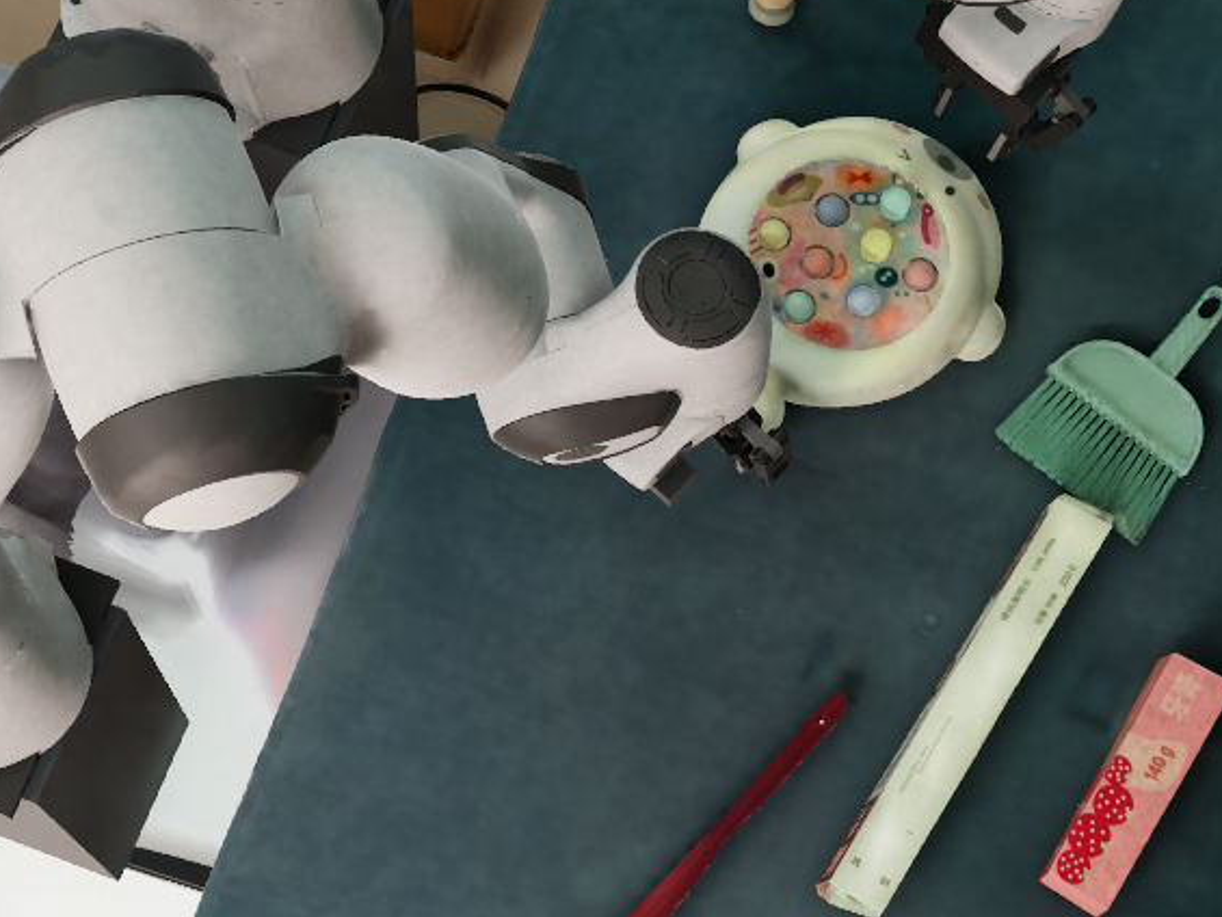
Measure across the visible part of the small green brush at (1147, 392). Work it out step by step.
True size ≈ 10.5 cm
Edge pixels: (1084, 344), (1202, 434)
Size in the image = sqrt((1202 - 1084)^2 + (434 - 344)^2) = 148 px
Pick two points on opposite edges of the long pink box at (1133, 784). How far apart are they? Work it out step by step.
True size ≈ 18.4 cm
Edge pixels: (1069, 899), (1200, 666)
Size in the image = sqrt((1200 - 1069)^2 + (899 - 666)^2) = 267 px
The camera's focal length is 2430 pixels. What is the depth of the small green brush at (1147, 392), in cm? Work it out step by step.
Distance from the camera = focal length * true size / size in the image = 2430 * 10.5 / 148 = 172.4 cm
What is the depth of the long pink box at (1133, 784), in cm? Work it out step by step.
Distance from the camera = focal length * true size / size in the image = 2430 * 18.4 / 267 = 167.5 cm
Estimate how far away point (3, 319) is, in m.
1.024
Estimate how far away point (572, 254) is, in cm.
138.8
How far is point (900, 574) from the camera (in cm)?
168.3
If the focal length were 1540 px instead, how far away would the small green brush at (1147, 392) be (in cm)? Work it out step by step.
Distance from the camera = focal length * true size / size in the image = 1540 * 10.5 / 148 = 109.3 cm
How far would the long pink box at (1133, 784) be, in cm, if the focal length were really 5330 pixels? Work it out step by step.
Distance from the camera = focal length * true size / size in the image = 5330 * 18.4 / 267 = 367.3 cm
